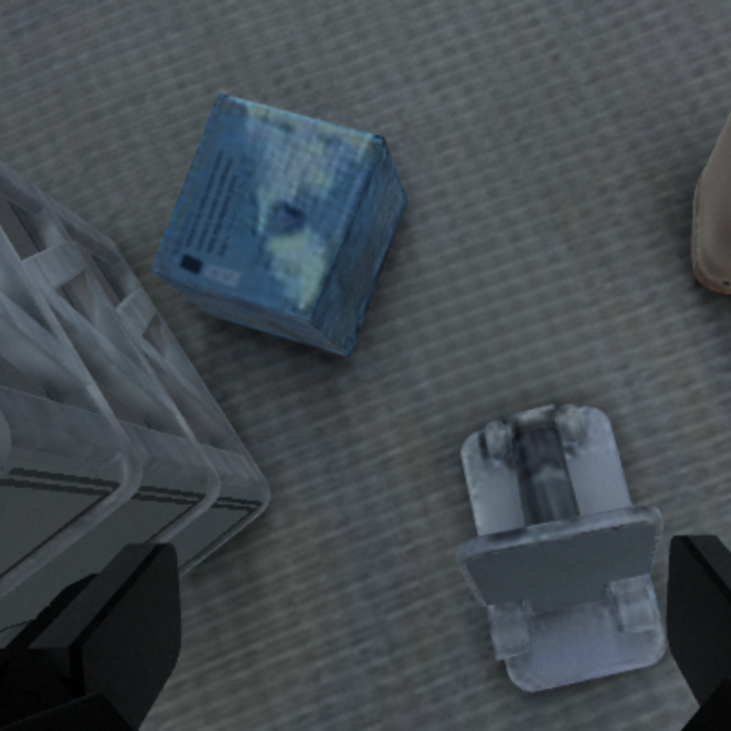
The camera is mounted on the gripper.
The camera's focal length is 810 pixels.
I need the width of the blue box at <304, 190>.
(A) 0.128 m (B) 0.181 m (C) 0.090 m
(C)
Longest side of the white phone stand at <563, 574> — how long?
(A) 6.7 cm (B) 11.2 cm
(B)
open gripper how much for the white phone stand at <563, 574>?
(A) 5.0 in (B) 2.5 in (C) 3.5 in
(B)
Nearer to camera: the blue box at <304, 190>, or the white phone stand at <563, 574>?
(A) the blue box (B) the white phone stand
(B)
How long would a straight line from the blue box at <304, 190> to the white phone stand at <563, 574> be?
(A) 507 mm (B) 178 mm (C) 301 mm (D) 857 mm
(B)
